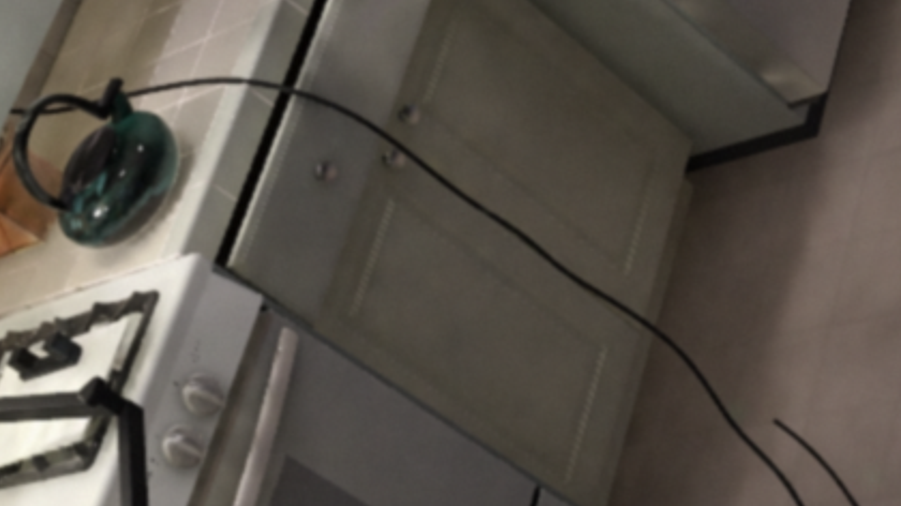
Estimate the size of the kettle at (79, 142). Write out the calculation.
Real size ≈ 22.0 cm
Edges: (36, 99), (154, 217)
Size in pixels = √((154 − 36)² + (217 − 99)²) = 167 px
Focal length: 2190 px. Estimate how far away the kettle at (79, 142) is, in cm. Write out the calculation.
Distance = focal length × real size / size in pixels = 2190 × 22.0 / 167 = 288.5 cm
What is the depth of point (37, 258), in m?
3.16
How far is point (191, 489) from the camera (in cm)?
269.1
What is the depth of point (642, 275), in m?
3.39
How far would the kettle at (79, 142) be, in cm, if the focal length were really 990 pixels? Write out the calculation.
Distance = focal length × real size / size in pixels = 990 × 22.0 / 167 = 130.4 cm
